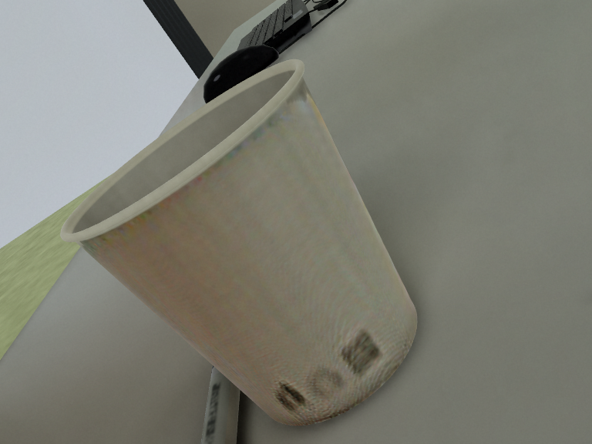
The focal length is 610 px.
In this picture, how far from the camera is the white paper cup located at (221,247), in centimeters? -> 12
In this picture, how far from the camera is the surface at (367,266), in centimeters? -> 14
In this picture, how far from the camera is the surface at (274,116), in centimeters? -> 12
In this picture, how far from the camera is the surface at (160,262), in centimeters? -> 12
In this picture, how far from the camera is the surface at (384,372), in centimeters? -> 15
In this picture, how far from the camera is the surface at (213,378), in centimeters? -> 18
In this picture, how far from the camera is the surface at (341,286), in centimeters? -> 14
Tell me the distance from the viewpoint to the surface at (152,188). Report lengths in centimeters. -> 18
